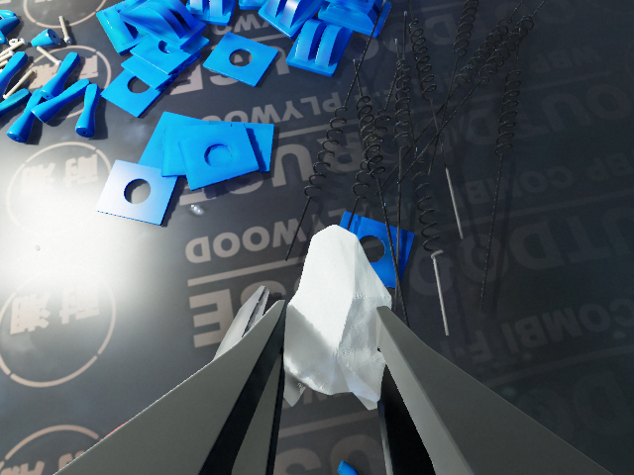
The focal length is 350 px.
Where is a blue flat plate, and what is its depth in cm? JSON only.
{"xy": [132, 106], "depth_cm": 22.5}
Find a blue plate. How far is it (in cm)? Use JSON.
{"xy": [242, 141], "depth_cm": 20.8}
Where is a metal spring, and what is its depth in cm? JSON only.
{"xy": [517, 71], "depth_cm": 21.8}
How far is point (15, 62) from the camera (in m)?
0.23
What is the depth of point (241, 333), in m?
0.17
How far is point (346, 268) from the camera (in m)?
0.11
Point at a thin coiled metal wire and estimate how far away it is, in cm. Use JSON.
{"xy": [402, 134], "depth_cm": 20.1}
